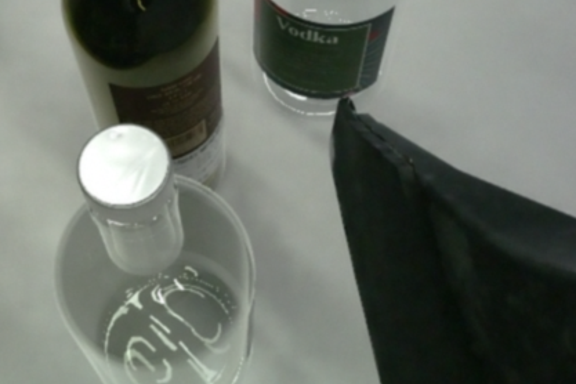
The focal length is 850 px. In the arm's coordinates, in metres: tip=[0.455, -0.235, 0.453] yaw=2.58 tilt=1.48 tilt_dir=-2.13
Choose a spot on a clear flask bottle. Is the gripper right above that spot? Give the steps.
Clear flask bottle: pixel (149, 283)
Spot straight below the gripper: below the picture
Gap right in the picture: about -0.018 m
Gap up in the picture: about 0.041 m
Picture right, in the arm's axes = (cos(yaw), sin(yaw)) = (cos(2.58), sin(2.58)) = (-0.846, 0.533)
Picture up, in the arm's axes = (-sin(yaw), cos(yaw)) = (-0.533, -0.846)
Move = gap right * picture right + gap up * picture up = -0.018 * (-0.846, 0.533) + 0.041 * (-0.533, -0.846) = (-0.007, -0.044) m
New position = tip + move = (0.455, -0.235) + (-0.007, -0.044) = (0.448, -0.279) m
Length of the move = sqrt((-0.007)^2 + (-0.044)^2) = 0.045 m
Lined up (within 0.02 m)? 0.045 >= 0.02, so no
